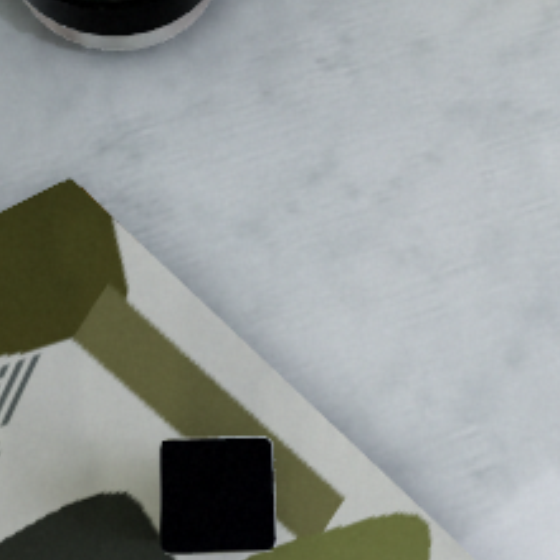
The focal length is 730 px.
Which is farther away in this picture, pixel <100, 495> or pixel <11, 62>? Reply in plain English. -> I'd go with pixel <11, 62>.
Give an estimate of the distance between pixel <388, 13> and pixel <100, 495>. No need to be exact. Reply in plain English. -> Around 8 inches, point to point.
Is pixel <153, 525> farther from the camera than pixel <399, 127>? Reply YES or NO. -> NO.
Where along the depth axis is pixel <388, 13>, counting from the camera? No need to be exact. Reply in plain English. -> Roughly 11 inches from the viewpoint.
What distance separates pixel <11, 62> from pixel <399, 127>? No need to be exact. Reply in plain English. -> I'd say 5 inches.
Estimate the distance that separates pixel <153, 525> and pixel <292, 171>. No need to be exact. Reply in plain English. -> Around 5 inches, point to point.
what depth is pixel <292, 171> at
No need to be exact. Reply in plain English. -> Around 10 inches.
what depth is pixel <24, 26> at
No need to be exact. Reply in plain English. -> 11 inches, roughly.
